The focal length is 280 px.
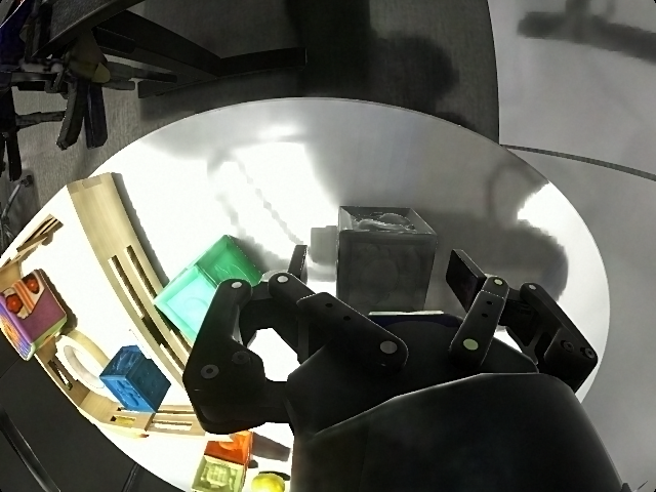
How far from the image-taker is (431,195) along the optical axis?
186 mm

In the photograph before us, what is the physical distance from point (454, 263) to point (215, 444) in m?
0.343

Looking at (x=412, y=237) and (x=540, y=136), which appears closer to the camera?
(x=412, y=237)

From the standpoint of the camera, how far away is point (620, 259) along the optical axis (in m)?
0.346

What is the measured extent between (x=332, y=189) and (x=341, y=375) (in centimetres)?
13.7

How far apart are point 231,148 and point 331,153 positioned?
0.227 ft

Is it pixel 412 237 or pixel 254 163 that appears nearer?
pixel 412 237

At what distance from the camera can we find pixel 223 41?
2.385 feet

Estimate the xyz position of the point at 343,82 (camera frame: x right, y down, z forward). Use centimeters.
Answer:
(5.0, -51.4, 78.1)

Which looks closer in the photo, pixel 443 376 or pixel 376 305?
pixel 443 376

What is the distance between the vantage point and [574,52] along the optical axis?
0.358 metres

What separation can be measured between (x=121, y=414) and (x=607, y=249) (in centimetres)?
92.9

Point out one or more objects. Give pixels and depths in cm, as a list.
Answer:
- colourful number cube (23,318): 17.1 cm

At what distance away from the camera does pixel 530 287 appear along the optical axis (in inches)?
4.22

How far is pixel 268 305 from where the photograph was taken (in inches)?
4.28

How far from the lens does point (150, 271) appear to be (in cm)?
21.0

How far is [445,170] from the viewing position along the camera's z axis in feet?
0.587

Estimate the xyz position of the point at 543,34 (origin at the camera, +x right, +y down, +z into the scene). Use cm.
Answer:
(57.2, -56.1, 43.4)
